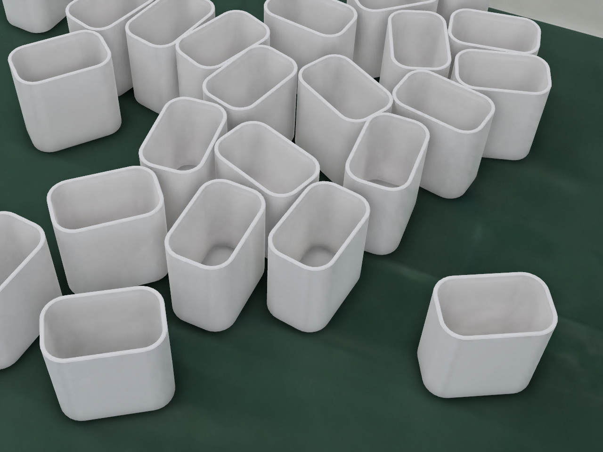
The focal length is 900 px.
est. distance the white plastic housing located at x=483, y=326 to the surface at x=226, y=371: 10.1 centimetres
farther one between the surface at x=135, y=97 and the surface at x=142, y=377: The surface at x=135, y=97
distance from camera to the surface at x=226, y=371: 34.4 centimetres
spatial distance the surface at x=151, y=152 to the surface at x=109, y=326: 7.9 centimetres
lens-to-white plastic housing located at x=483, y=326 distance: 35.1 centimetres
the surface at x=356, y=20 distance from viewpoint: 41.9 centimetres
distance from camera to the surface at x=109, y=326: 32.9 centimetres
